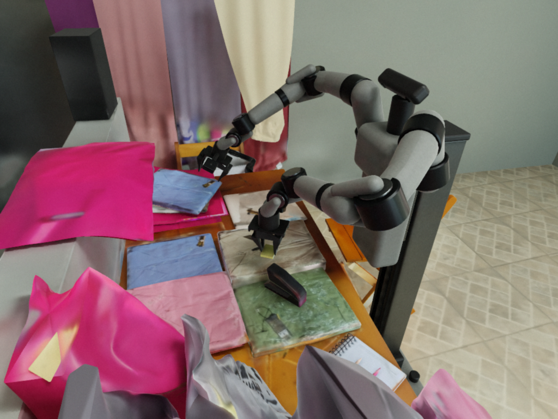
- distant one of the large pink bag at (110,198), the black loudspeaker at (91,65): The black loudspeaker.
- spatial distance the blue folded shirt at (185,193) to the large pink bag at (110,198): 0.586 m.
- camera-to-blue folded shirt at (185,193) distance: 1.468 m.
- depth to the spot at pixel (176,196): 1.450 m.
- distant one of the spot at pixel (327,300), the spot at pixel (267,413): The spot at pixel (327,300).
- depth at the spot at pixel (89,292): 0.568 m.
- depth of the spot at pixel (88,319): 0.559 m.
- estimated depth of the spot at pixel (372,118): 1.044 m.
